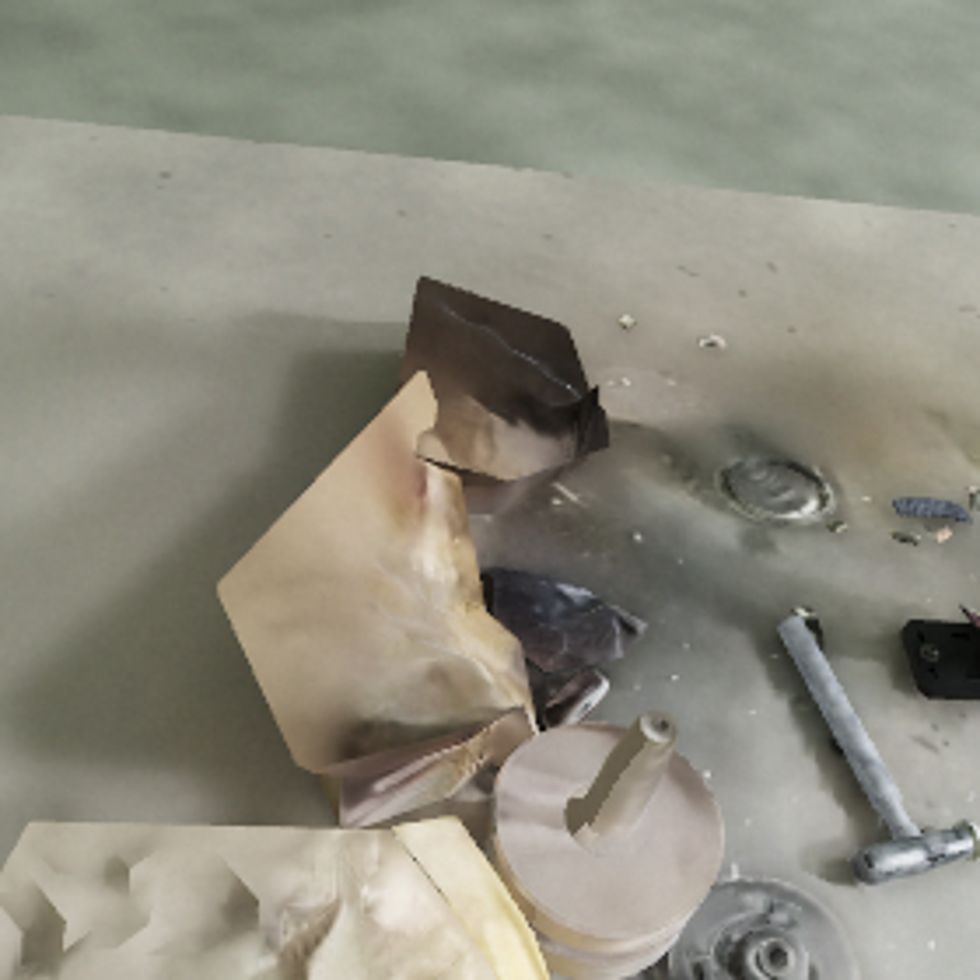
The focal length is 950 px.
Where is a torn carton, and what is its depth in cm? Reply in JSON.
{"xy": [386, 673], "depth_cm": 54.9}
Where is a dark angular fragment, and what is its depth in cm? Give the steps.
Location: (474, 348)
Edges: (435, 280), (540, 489)
Size in pixels = sqrt((540 - 435)^2 + (489 - 280)^2) = 234 px
Physical size: about 21.0 cm
Depth = focal length * physical size / size in pixels = 950 * 21.0 / 234 = 85.3 cm
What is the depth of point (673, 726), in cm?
45.3
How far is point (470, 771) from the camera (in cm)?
64.4
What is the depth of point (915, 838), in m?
0.642
